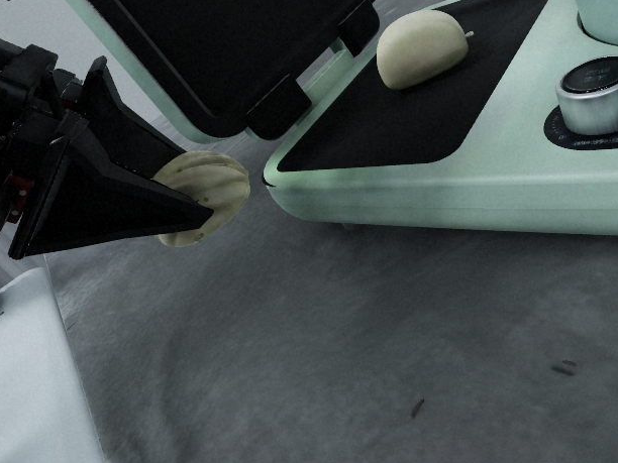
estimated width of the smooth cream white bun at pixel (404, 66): 0.061 meters
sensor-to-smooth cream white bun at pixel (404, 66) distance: 0.351 meters
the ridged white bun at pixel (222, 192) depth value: 0.249 meters
